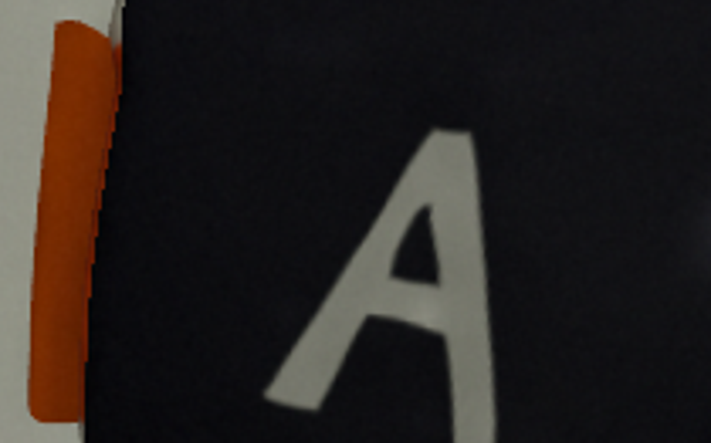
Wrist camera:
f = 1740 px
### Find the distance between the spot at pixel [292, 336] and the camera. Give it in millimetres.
approximately 197 mm

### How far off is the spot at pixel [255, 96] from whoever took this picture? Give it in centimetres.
approximately 19.3 cm

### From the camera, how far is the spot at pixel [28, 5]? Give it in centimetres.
approximately 35.6 cm

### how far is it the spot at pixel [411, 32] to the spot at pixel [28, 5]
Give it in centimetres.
approximately 18.0 cm

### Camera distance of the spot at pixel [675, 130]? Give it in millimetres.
approximately 191 mm

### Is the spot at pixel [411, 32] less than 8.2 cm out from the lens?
no

